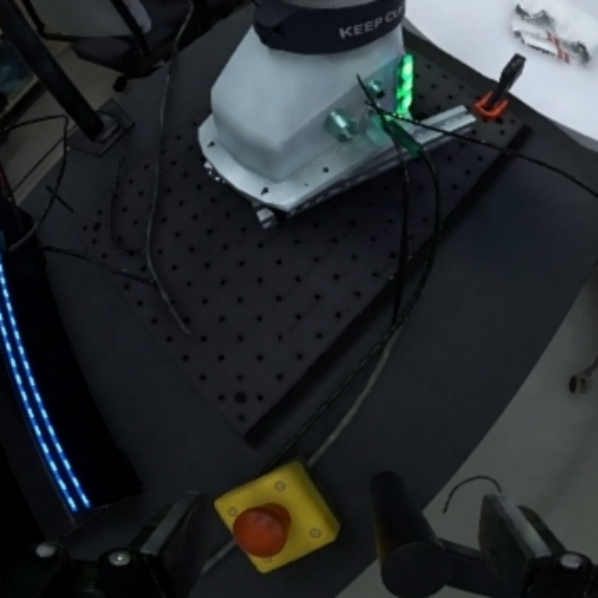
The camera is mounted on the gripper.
Q: I want to know how far the white towel at pixel (556,30) is from the camera. Use a full sentence.
A: The white towel at pixel (556,30) sits 18.3 inches from the camera.
Q: Depth of the stop button at pixel (268,530) from the viewer? Use a full sentence.
A: The estimated depth of the stop button at pixel (268,530) from the camera is 9.8 inches.
Q: In the actual world, the white towel at pixel (556,30) is how far from the stop button at pixel (268,530)? Use a full sentence.
A: Going straight from the white towel at pixel (556,30) to the stop button at pixel (268,530) covers 30.8 inches.
